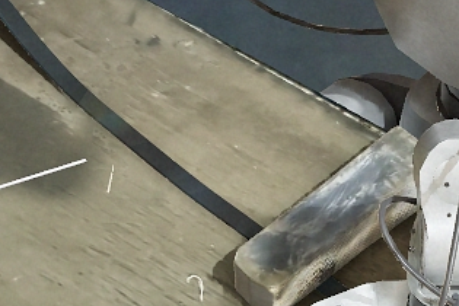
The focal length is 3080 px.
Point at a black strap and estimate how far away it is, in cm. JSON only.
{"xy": [12, 13], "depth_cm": 249.6}
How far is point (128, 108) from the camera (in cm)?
245.1
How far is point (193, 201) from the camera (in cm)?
237.9
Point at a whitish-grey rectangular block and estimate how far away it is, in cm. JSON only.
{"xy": [318, 244], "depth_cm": 229.1}
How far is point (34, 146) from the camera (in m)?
2.43
